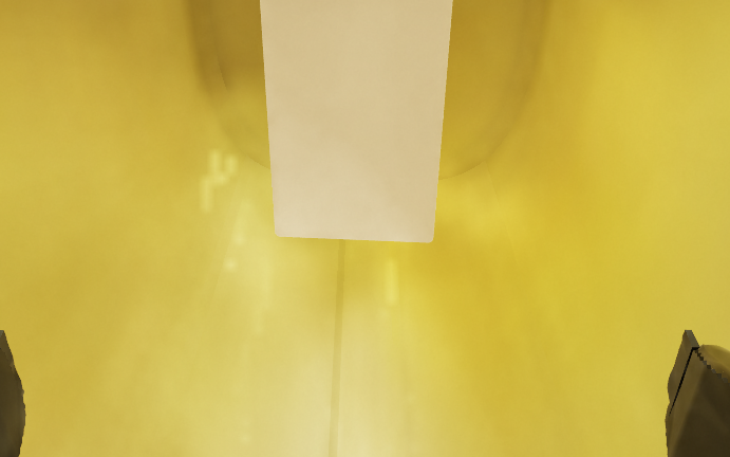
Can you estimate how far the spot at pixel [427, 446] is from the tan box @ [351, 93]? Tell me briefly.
Straight line: 5.4 inches.

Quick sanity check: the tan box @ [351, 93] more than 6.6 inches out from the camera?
yes

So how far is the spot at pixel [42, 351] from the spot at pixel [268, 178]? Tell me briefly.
Just about 8.2 inches.

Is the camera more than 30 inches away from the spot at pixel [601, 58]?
no

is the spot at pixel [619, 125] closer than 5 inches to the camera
no

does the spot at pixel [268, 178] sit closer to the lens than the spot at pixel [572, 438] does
no

